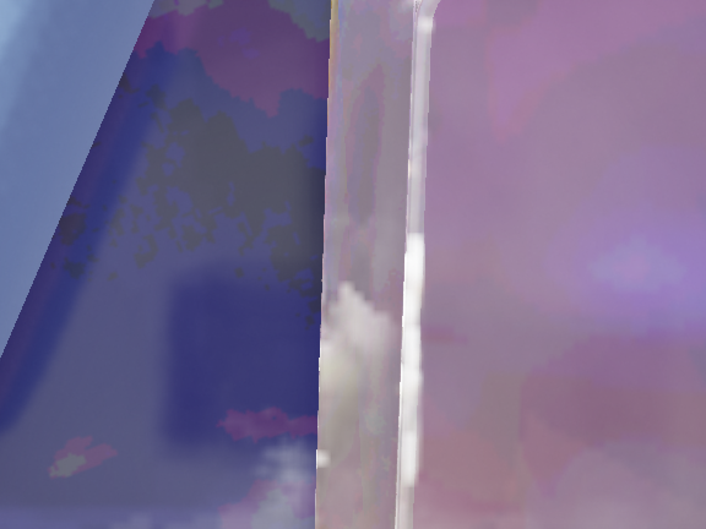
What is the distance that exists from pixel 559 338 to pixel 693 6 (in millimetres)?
55

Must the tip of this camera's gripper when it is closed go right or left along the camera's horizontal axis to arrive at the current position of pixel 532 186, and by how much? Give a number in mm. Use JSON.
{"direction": "right", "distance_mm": 38}

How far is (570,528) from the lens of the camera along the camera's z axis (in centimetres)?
14.2

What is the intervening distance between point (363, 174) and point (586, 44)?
42 mm

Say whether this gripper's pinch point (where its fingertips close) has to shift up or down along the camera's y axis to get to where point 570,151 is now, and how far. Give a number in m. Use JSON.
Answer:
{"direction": "up", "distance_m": 0.037}

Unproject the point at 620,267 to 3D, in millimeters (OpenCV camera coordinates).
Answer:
(42, 0, 139)

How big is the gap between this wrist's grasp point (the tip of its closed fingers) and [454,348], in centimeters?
6.8

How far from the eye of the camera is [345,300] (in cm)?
15.4

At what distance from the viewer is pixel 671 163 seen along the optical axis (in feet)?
0.450

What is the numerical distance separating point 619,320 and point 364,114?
2.15 inches

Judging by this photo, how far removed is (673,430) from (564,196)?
41mm

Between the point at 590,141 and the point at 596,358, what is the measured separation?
0.034 m

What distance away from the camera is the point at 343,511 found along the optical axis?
0.511 ft

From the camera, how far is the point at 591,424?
0.461ft

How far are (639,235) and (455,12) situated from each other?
46 millimetres

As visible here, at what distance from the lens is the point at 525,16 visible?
0.139 m

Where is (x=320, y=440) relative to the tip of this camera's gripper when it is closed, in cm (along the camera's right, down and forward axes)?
(0.3, 1.3, 7.6)

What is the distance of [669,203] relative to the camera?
137 mm

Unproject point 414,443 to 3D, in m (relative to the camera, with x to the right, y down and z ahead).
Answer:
(0.010, 0.030, 0.144)

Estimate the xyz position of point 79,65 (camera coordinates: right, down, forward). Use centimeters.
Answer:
(-4.2, -3.1, 13.3)

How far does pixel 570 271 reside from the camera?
140 millimetres

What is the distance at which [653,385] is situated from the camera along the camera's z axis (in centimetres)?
13.9
